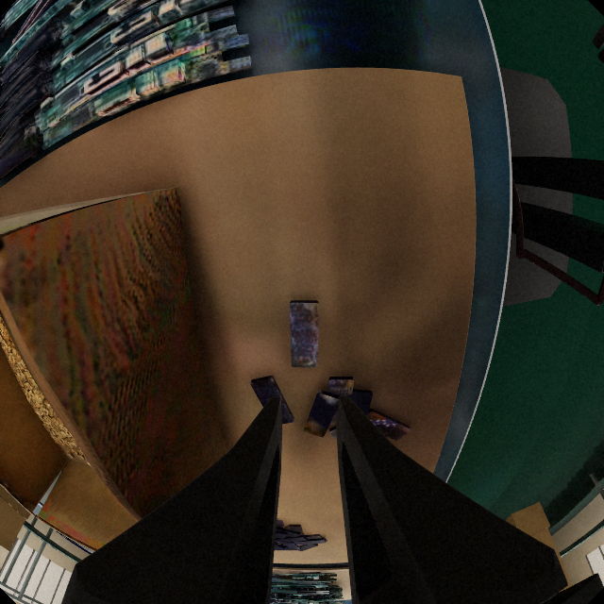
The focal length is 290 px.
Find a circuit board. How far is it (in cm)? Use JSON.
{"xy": [136, 28], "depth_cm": 5.3}
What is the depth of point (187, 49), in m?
0.06
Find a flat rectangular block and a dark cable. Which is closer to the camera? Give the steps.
Flat rectangular block: pixel (304, 340), depth ≈ 10.4 cm
Dark cable: pixel (546, 265), depth ≈ 8.0 cm
Comparison: 8.0 < 10.4
Closer to the camera: dark cable
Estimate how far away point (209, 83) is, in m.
0.07
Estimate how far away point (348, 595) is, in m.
0.41
